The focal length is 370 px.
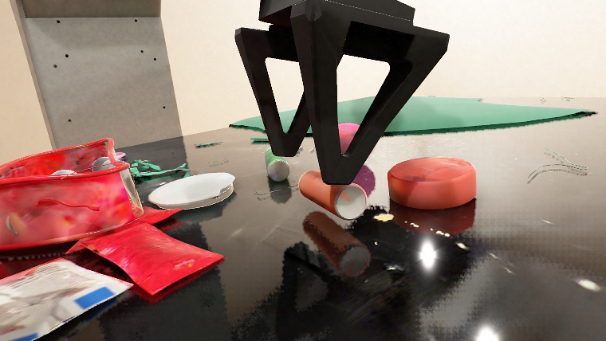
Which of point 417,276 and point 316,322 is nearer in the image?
point 316,322

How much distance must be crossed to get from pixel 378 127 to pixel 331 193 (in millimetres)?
42

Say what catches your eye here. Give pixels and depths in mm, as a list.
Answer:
- red sachet (156, 263): 171 mm
- large green fabric sheet (412, 114): 498 mm
- white round disc (207, 186): 272 mm
- orange-red disc (445, 178): 212 mm
- green thread spool (278, 174): 288 mm
- orange thread spool (320, 193): 202 mm

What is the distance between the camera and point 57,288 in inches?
6.23

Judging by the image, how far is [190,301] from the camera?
150 mm

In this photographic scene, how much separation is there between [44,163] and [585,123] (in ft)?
1.706

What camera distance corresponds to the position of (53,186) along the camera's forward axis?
7.90 inches

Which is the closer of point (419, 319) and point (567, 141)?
point (419, 319)

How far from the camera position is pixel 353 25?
0.148 metres

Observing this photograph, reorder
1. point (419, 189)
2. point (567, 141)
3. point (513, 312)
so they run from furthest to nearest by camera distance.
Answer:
1. point (567, 141)
2. point (419, 189)
3. point (513, 312)

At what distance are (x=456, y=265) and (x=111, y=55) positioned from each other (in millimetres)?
570

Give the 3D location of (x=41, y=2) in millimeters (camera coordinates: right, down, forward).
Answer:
(-340, -218, 485)

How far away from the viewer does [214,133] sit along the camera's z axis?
21.74 inches

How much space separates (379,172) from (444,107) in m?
0.293

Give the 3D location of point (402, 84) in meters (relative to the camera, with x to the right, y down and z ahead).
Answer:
(0.043, -0.038, 0.163)

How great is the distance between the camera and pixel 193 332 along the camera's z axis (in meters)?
0.132

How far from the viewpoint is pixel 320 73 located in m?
0.147

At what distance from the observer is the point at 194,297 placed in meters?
0.152
